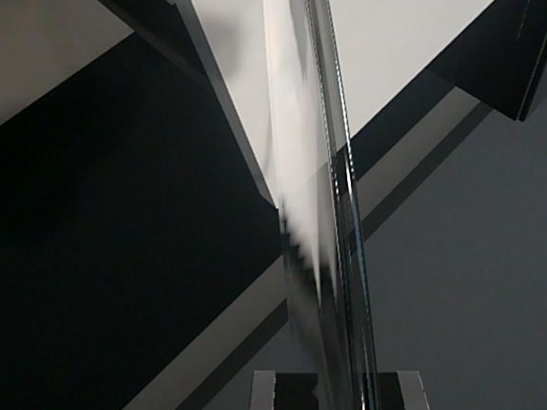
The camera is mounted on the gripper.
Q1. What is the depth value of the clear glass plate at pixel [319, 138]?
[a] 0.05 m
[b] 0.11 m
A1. [b]

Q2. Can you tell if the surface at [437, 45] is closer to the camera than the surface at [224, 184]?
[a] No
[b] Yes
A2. [b]

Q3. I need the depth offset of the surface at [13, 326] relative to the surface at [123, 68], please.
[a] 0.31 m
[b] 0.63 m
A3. [a]

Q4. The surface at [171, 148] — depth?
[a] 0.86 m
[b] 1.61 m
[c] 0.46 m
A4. [b]

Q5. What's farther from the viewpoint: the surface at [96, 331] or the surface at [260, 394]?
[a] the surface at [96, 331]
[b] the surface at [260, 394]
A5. [a]

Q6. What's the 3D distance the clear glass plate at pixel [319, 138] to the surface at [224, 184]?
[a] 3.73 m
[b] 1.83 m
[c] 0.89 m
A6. [b]

